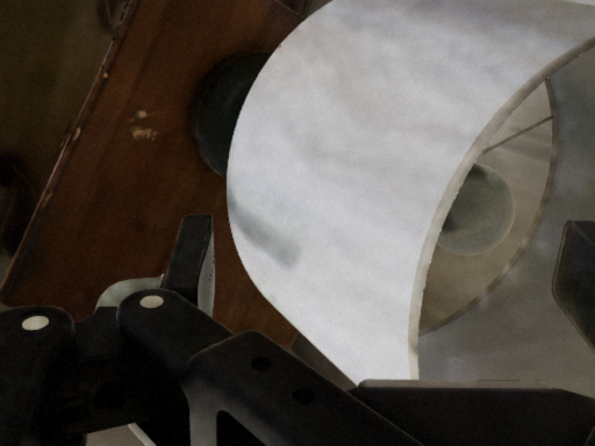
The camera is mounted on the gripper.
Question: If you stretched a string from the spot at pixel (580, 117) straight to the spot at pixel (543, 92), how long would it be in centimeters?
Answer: Around 28.2 cm, point to point.

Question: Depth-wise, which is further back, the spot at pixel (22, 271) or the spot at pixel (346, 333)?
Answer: The spot at pixel (22, 271) is deeper.

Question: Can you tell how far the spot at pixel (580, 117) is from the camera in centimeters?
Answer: It's 50.4 cm away.

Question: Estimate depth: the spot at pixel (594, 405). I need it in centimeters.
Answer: Close to 9.7 cm.

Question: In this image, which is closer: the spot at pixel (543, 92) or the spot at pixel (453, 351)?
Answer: That's the spot at pixel (453, 351).

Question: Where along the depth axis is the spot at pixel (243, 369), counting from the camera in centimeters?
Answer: Looks like 9.1 cm.

